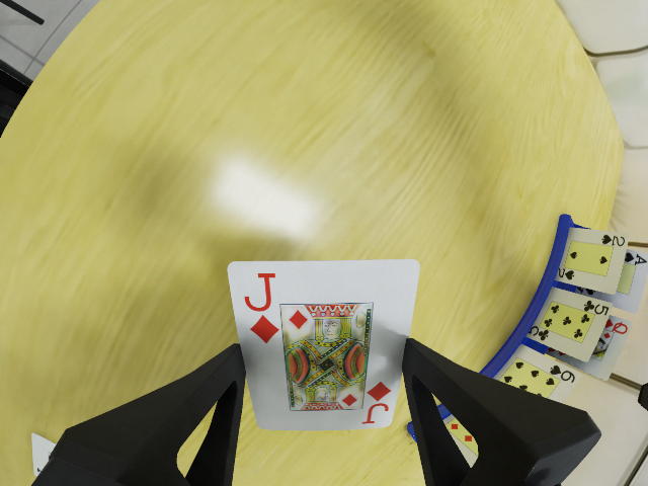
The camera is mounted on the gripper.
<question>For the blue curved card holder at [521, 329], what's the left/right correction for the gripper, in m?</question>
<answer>right 0.209m</answer>
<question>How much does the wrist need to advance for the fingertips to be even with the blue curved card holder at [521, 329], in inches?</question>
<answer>4.9in</answer>
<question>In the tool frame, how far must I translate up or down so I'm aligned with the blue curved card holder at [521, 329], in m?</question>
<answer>down 0.099m</answer>
